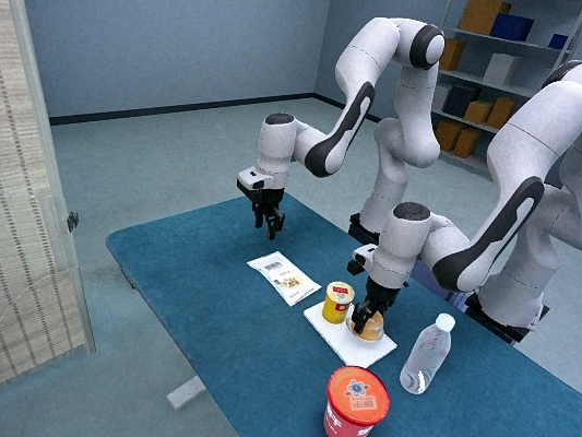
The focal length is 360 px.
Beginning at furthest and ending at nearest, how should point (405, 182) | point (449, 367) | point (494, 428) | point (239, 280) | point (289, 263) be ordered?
1. point (405, 182)
2. point (289, 263)
3. point (239, 280)
4. point (449, 367)
5. point (494, 428)

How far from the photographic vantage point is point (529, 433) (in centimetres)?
77.7

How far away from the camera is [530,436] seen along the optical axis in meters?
0.77

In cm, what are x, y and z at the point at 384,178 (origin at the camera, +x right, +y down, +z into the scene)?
(32.2, -13.7, 123.8)

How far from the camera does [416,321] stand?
3.304ft

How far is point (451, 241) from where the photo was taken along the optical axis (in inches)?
27.55

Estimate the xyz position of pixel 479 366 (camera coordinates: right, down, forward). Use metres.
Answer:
(0.477, 0.374, 0.908)

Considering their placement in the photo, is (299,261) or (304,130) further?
(299,261)

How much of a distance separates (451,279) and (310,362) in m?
0.38

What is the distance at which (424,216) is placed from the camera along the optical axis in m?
0.69

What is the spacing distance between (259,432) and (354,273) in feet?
1.23

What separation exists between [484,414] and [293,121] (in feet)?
2.59

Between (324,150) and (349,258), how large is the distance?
1.561ft

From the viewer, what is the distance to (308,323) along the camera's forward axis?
0.94 metres

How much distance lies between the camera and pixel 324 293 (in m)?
1.05

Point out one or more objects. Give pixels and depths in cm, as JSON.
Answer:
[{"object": "yellow round container", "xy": [335, 317], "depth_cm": 93.1}, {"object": "clear water bottle", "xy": [424, 350], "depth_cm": 74.8}, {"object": "white snack bag", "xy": [286, 285], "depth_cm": 103.5}, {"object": "orange jelly cup", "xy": [373, 327], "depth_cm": 85.7}]

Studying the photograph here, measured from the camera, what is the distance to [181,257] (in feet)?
3.57

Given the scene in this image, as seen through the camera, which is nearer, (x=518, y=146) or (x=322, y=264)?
(x=518, y=146)
